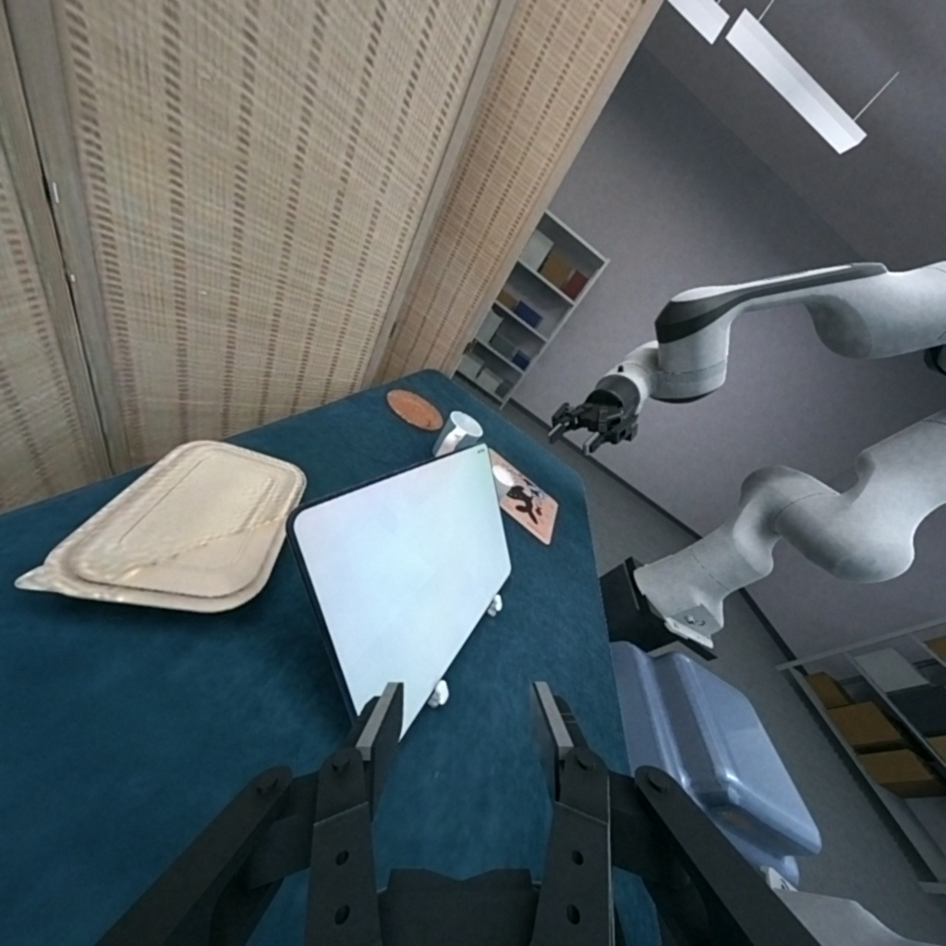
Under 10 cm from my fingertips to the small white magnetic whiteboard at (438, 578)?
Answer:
no
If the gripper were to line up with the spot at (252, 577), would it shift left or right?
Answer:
left
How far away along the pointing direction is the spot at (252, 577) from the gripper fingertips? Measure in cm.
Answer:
11.7 cm
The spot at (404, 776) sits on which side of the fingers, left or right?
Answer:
left
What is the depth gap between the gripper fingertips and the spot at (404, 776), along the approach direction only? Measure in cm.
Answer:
13.7 cm
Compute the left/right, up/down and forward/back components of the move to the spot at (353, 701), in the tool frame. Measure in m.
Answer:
left 0.086 m / down 0.054 m / forward 0.086 m
